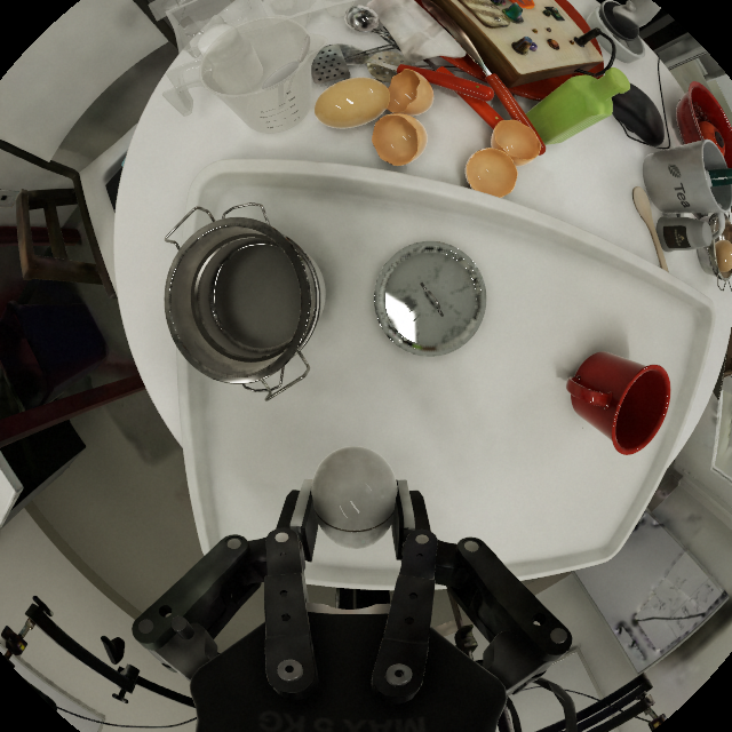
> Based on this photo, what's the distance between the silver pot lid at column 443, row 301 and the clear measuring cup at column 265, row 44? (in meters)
About 0.271 meters, straight-line.
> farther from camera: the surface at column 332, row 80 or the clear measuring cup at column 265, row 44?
I think the surface at column 332, row 80.
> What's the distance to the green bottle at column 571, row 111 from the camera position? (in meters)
Approximately 0.164 meters.
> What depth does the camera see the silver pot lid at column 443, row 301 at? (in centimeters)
That's 26.5 centimeters.
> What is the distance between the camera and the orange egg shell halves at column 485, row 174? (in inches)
9.4 inches, roughly.
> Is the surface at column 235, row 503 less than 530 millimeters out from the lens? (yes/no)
yes
